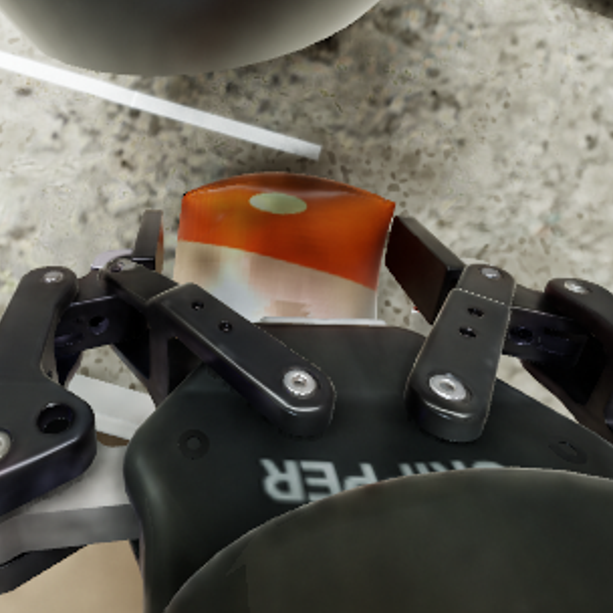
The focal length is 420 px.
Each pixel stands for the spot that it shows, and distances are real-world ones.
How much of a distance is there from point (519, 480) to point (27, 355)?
76mm

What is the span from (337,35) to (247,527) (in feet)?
0.760

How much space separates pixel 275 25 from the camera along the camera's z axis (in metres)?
0.090

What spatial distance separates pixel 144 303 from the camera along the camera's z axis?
0.095 m

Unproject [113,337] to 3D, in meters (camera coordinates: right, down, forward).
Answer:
(-0.053, 0.007, 0.111)

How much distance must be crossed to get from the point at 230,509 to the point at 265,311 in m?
0.104

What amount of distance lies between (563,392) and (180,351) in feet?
0.320

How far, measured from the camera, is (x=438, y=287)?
0.144 meters

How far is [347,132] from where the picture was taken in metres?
0.217

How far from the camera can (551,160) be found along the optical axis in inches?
9.75

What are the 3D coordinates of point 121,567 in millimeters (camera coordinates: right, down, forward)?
(-83, 104, 199)

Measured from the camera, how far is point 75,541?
7.3 cm

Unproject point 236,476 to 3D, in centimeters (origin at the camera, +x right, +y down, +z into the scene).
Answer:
(-1.3, 2.3, 7.2)

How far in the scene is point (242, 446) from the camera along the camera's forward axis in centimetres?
7.6

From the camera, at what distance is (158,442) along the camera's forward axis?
0.239ft

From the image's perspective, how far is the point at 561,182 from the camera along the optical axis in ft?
0.819
